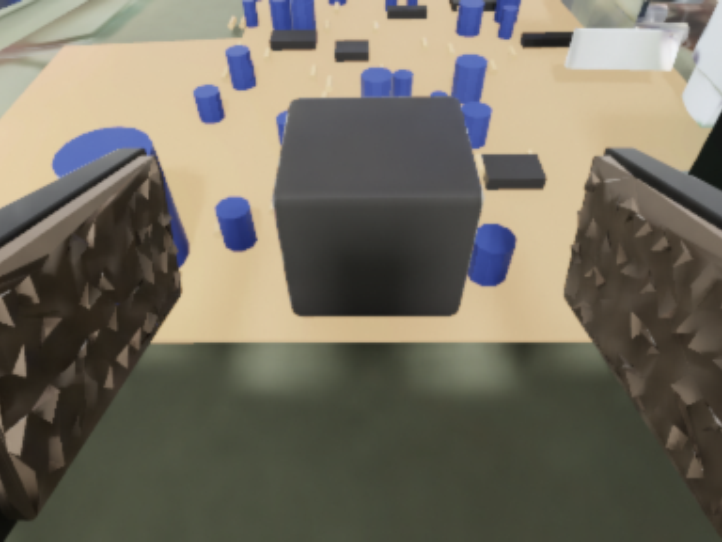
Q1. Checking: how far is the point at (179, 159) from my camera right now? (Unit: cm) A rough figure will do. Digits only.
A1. 18

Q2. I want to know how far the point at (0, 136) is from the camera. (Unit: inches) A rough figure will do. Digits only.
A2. 8

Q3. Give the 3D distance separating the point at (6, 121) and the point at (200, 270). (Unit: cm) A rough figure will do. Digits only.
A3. 13

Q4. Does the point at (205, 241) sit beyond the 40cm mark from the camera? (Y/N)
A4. N.

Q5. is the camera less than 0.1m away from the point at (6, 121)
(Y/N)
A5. N.

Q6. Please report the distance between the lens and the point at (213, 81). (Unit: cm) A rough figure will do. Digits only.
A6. 22

